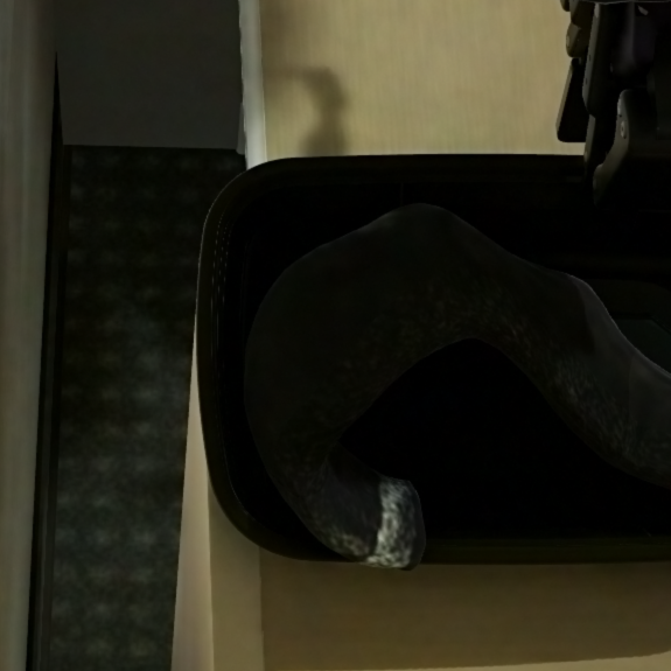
**Question:** Who's closer to the camera, point 198,202 or point 568,264? Answer in a sentence.
**Answer:** Between point 198,202 and point 568,264, the one closer to the camera is point 568,264.

**Question:** is point 177,351 behind the black sock @ 575,350 depth-wise
(yes/no)
**Answer:** Yes

**Question:** At what distance from the camera does point 375,117 appear? Answer in a sentence.
**Answer:** Seen from the camera, point 375,117 lies at a depth of 0.979 meters.

